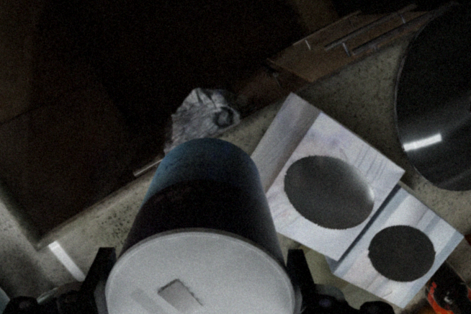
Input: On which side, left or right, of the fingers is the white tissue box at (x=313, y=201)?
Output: Right.
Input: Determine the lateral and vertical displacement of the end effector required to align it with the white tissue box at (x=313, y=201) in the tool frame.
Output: Right 9.5 cm; down 3.6 cm.
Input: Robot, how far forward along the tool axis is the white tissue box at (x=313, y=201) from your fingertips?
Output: About 13.5 cm.
